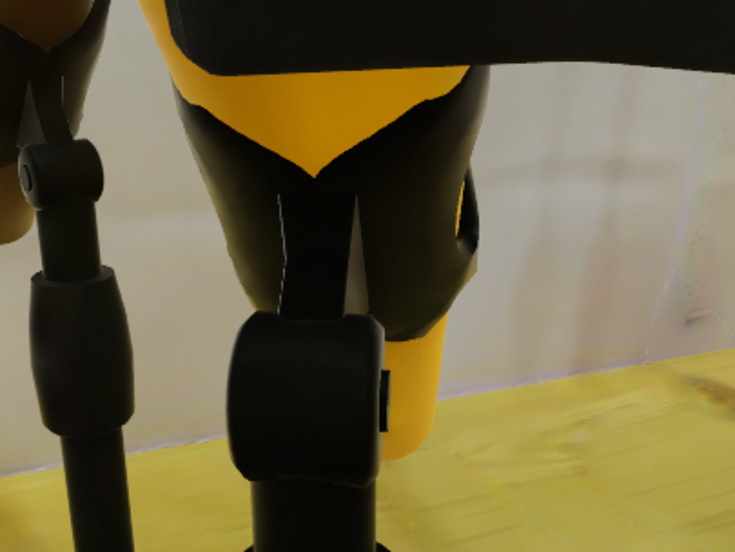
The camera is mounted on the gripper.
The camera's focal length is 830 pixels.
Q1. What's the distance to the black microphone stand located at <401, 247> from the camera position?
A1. 9.2 centimeters

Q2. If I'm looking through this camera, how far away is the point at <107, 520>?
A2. 20.8 centimeters

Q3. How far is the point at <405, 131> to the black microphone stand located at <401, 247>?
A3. 1.9 centimeters

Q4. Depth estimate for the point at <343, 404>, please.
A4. 7.2 centimeters

